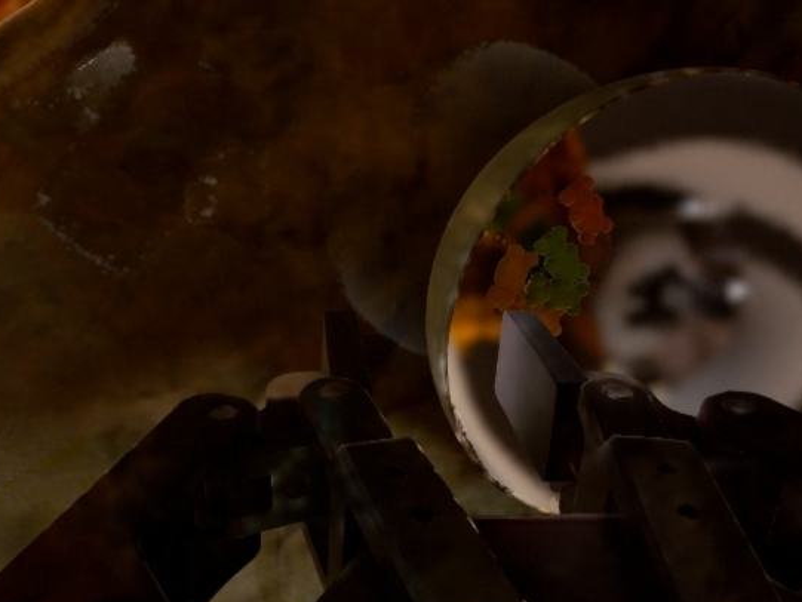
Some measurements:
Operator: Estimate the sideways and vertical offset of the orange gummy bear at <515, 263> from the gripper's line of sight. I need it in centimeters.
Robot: right 4 centimetres / up 0 centimetres
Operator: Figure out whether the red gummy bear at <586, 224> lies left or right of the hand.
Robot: right
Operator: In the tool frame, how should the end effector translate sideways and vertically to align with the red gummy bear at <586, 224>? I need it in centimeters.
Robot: right 6 centimetres / up 1 centimetre
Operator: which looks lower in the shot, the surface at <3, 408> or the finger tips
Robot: the surface at <3, 408>
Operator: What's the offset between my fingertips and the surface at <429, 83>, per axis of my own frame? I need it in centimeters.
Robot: right 1 centimetre / up 5 centimetres / forward 6 centimetres
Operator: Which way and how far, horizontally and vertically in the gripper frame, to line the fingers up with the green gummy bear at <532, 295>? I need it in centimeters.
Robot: right 5 centimetres / down 1 centimetre
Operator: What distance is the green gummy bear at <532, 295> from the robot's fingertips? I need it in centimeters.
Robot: 8 centimetres
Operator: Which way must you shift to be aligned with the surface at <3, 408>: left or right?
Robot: left
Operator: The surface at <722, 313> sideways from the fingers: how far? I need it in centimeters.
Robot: right 11 centimetres
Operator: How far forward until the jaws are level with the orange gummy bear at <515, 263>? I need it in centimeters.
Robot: 6 centimetres
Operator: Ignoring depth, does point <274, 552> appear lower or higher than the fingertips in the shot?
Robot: lower
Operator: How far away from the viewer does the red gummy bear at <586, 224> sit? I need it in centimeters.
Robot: 23 centimetres
